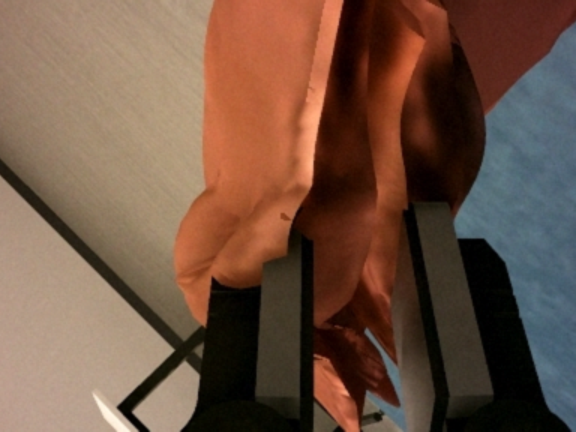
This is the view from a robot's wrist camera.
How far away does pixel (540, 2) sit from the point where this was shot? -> Around 17.7 cm.
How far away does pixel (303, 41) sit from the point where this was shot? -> Around 11.2 cm.
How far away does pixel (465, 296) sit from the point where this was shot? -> Around 11.4 cm.
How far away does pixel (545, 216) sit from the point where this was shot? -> Around 47.0 cm.
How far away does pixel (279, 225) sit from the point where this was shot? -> Around 11.8 cm.
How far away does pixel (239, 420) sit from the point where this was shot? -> Around 9.7 cm.
